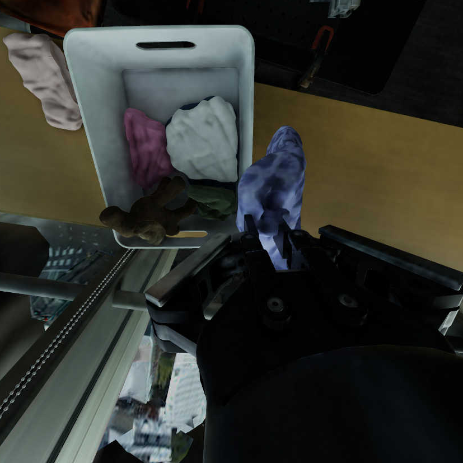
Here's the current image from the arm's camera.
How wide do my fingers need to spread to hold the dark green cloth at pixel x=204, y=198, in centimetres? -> 9.7 cm
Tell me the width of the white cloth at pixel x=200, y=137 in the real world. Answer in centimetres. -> 15.9 cm
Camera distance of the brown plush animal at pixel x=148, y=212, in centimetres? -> 39.4 cm
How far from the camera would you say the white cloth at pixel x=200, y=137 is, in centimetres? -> 41.7 cm
